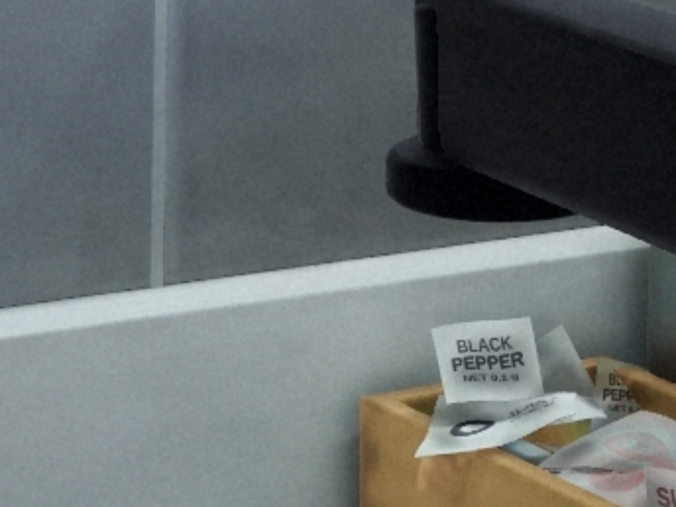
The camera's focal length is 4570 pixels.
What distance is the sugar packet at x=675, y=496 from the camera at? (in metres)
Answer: Approximately 1.28 m.
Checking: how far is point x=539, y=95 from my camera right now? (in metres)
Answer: Approximately 0.59 m.
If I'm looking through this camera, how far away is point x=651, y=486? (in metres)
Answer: Approximately 1.29 m.
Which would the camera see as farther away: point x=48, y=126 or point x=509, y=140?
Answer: Point x=48, y=126.
